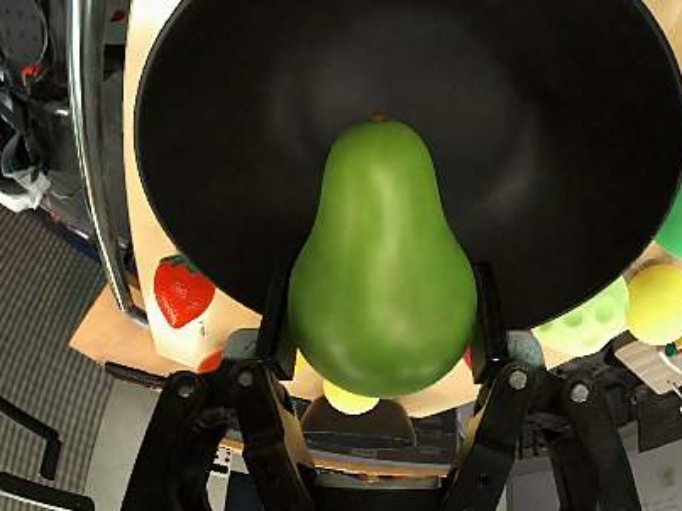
Query: Work out how far the gripper fingertips are from the yellow ball at <669, 293>. Use inches. Format: JSON
Result: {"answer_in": 7.9}
